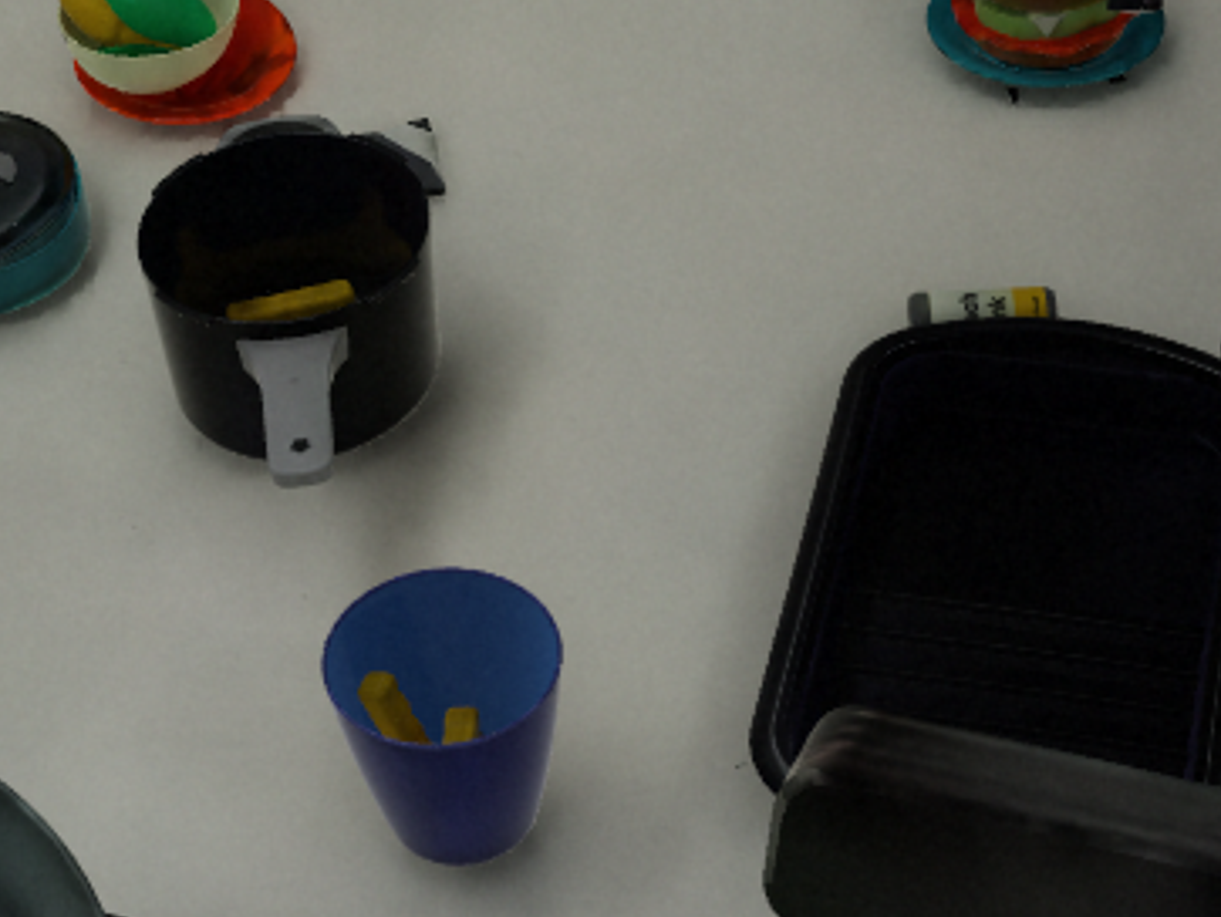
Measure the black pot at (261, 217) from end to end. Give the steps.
Actual size ≈ 10.8 cm
Edge pixels: (159, 334), (434, 265)
Size in the image = sqrt((434 - 159)^2 + (334 - 265)^2) = 284 px
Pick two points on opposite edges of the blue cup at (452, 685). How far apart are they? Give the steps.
Actual size ≈ 9.5 cm
Edge pixels: (407, 573), (515, 843)
Size in the image = sqrt((515 - 407)^2 + (843 - 573)^2) = 291 px
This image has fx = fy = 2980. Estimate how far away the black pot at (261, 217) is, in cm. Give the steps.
Depth = focal length * actual size / size in the image = 2980 * 10.8 / 284 = 113.3 cm
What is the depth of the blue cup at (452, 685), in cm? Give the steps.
Depth = focal length * actual size / size in the image = 2980 * 9.5 / 291 = 97.3 cm
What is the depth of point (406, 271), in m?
1.11
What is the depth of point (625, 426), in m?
1.14
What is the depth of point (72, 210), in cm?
126.7
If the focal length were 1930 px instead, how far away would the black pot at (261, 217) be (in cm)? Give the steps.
Depth = focal length * actual size / size in the image = 1930 * 10.8 / 284 = 73.4 cm
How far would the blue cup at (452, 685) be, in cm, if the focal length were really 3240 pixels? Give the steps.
Depth = focal length * actual size / size in the image = 3240 * 9.5 / 291 = 105.8 cm
